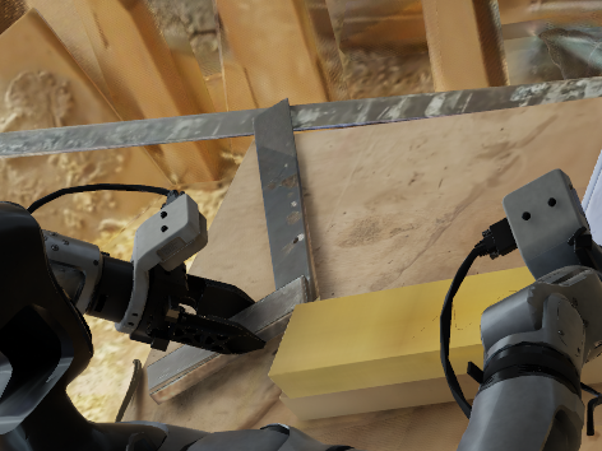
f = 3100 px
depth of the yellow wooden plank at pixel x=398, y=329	2.27 m
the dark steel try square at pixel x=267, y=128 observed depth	2.66 m
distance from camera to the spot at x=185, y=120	2.75 m
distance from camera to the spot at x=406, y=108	2.57 m
